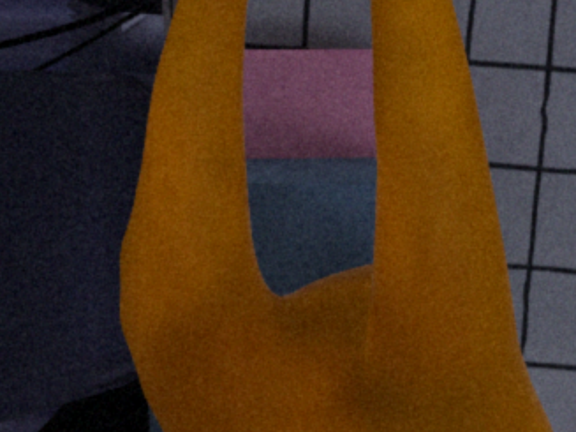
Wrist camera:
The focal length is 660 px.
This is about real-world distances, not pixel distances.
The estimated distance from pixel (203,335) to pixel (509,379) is 4.8 cm.
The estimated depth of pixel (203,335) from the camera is 10.9 cm.
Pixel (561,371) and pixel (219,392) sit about 25.4 cm from each other.
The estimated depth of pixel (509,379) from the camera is 9.2 cm.
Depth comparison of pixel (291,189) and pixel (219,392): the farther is pixel (291,189).
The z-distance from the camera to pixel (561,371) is 31.6 cm.
